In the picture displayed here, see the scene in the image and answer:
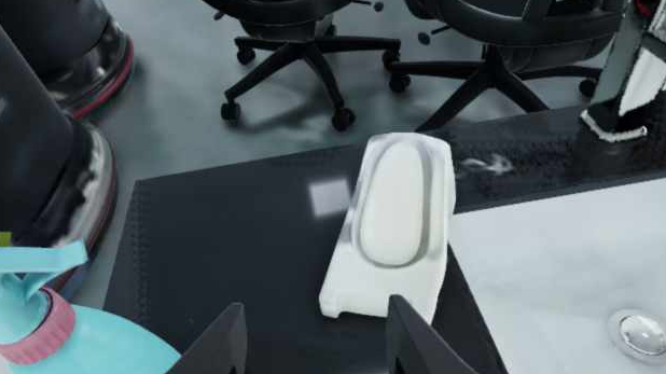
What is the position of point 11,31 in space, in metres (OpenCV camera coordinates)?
(-1.002, -0.482, 1.358)

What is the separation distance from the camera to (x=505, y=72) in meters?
1.27

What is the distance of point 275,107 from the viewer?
1528mm

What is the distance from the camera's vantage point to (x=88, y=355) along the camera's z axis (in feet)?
0.65

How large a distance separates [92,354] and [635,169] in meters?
0.46

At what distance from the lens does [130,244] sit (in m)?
0.41

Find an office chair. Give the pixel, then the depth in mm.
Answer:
(297, 0), 1130 mm

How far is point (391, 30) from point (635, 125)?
1.54 m

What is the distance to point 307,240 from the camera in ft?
1.27

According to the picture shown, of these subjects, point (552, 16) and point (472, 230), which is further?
point (552, 16)

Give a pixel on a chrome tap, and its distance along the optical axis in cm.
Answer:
(651, 11), 36.5 cm

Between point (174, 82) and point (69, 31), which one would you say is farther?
point (174, 82)

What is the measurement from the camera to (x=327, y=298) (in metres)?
0.31

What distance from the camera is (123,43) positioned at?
1763mm

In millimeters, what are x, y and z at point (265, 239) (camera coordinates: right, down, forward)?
(-61, 48, 393)

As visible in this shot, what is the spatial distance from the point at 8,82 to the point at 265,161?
82.8cm

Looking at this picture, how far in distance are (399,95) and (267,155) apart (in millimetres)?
505

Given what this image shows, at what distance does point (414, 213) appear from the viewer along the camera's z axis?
0.32m

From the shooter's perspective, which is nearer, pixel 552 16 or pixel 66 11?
pixel 552 16
